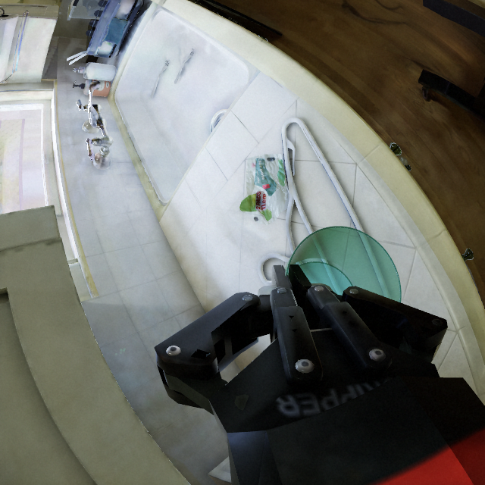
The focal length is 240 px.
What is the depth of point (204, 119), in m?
0.753
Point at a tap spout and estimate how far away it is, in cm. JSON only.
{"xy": [94, 118], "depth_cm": 60.0}
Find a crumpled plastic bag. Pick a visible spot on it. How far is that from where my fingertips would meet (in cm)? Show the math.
Where the fingertips would meet: at (284, 277), depth ≈ 16.8 cm
Crumpled plastic bag: at (261, 198), depth ≈ 41.5 cm
Forward = object depth - fingertip depth = 41.5 - 16.8 = 24.7 cm
Right of the fingertips ≈ 0.4 cm
Down from the fingertips ≈ -10.1 cm
Distance = sqrt(forward^2 + right^2 + down^2) = sqrt(24.7^2 + 0.4^2 + (-10.1)^2) = 26.7 cm
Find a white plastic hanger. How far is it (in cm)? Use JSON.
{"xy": [316, 148], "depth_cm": 35.4}
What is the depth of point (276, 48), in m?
0.350
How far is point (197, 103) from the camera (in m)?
0.761
